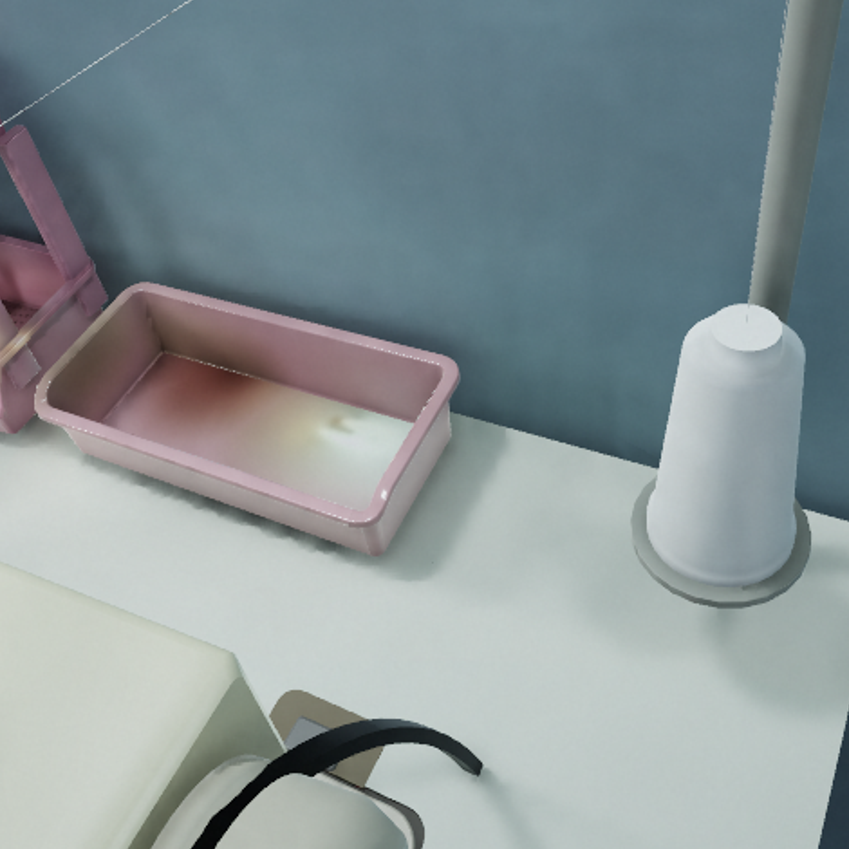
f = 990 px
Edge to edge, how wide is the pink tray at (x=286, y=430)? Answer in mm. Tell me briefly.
About 121 millimetres.
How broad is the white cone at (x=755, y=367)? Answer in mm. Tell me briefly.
Looks like 49 millimetres.
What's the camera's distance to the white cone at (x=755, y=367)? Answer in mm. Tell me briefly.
I'd say 348 millimetres.
